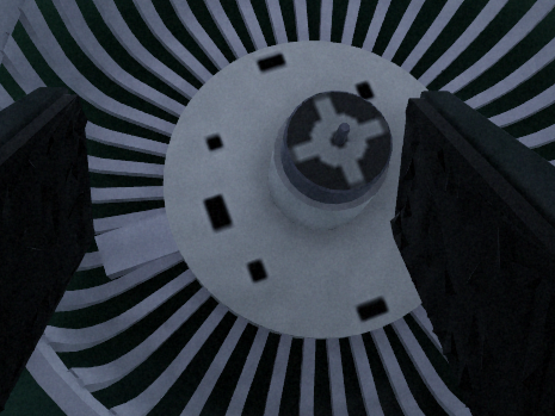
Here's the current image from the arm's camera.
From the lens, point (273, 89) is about 18.4 centimetres away.
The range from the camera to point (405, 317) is 17.9 centimetres.
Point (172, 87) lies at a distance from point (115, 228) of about 4.6 centimetres.
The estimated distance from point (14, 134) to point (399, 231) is 5.3 centimetres.
